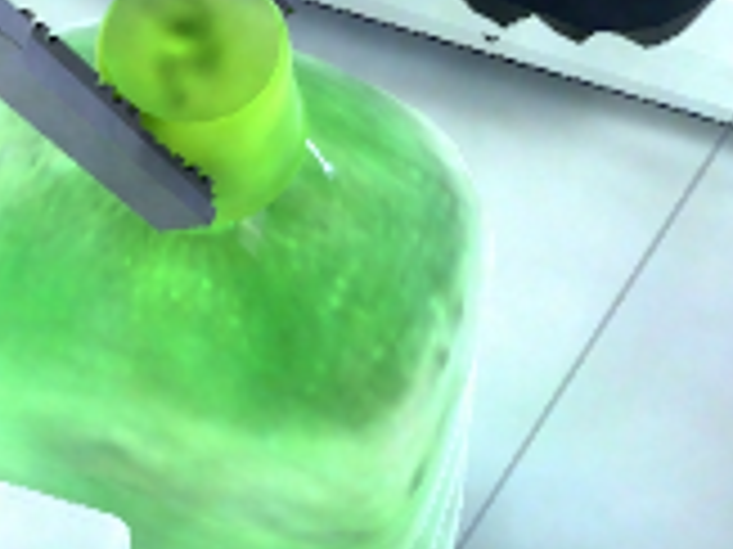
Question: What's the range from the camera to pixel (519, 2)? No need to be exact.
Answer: 1.6 meters

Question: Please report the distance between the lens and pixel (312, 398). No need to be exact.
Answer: 1.5 meters

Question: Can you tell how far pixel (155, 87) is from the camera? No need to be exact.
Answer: 1.4 meters

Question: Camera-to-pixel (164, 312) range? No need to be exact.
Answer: 1.4 meters

